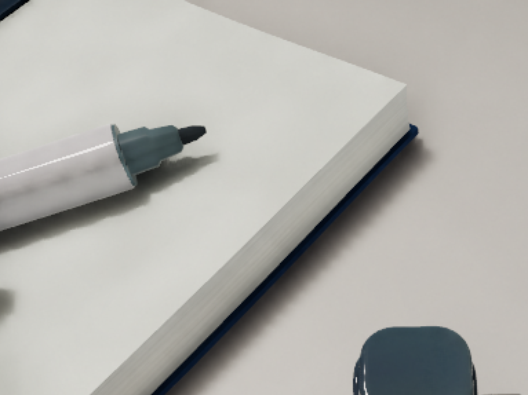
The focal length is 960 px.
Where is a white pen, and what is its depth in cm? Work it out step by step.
Position in the image: (37, 179)
Edges: (33, 148), (53, 213)
Size in the image = √((53 − 33)² + (213 − 148)²) = 68 px
Physical size ≈ 1.7 cm
Depth = focal length × physical size ÷ size in the image = 960 × 1.7 ÷ 68 = 24.0 cm
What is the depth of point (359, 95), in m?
0.256
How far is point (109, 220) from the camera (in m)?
0.245
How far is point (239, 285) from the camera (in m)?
0.239
